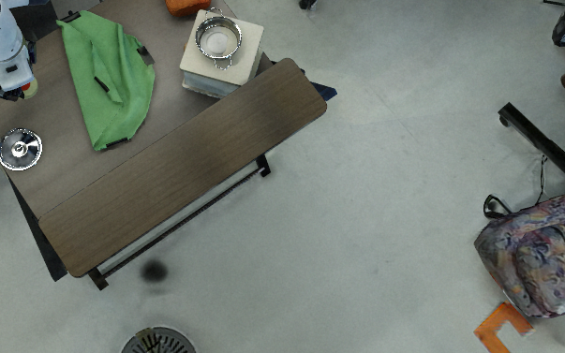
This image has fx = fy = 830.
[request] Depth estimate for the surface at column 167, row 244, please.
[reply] ~2.49 metres
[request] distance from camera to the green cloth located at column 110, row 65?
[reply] ~1.87 metres
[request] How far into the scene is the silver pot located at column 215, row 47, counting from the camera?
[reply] ~1.79 metres
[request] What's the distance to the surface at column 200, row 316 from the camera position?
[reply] ~2.44 metres
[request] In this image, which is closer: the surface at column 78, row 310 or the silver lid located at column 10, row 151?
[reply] The silver lid located at column 10, row 151
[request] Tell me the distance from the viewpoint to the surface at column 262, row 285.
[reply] ~2.48 metres
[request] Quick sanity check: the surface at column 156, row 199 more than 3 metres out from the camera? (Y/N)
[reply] N
